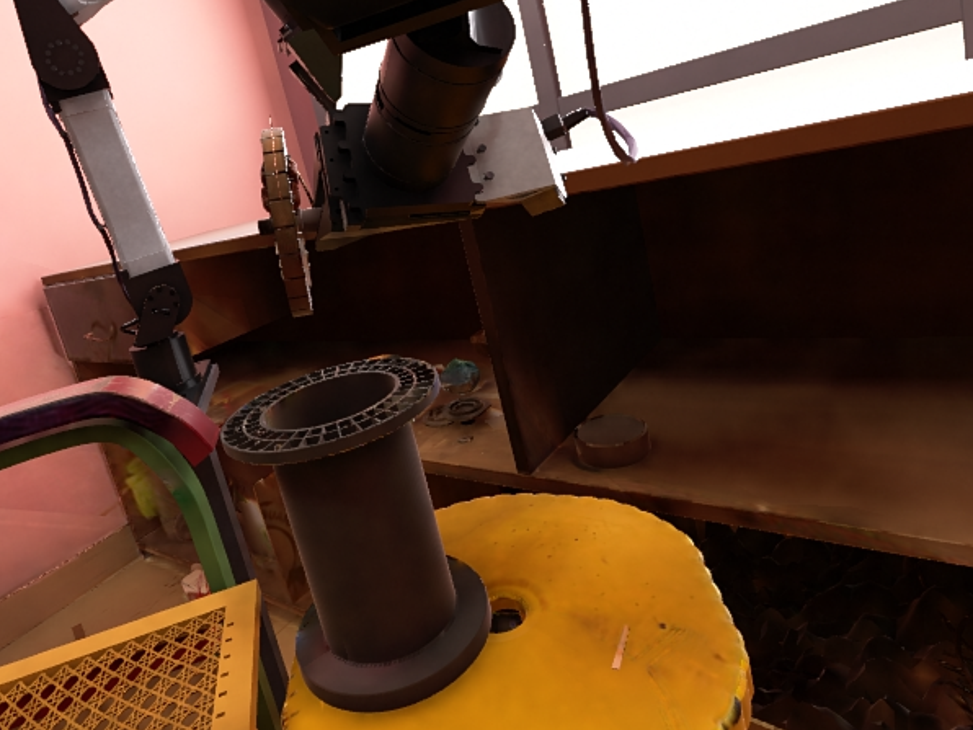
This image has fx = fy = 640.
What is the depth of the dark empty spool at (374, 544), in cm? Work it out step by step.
Real span: about 23.9 cm
Endpoints: (317, 370), (426, 698)
Span in the image = sqrt((426 - 317)^2 + (698 - 370)^2) = 346 px
Distance from the camera = focal length * real span / span in the image = 640 * 23.9 / 346 = 44.2 cm
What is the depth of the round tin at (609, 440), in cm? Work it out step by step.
Real span: about 8.0 cm
Endpoints: (576, 448), (648, 433)
Span in the image = sqrt((648 - 576)^2 + (448 - 433)^2) = 74 px
Distance from the camera = focal length * real span / span in the image = 640 * 8.0 / 74 = 69.2 cm
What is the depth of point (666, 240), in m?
1.005
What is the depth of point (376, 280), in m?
1.446
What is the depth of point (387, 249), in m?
1.395
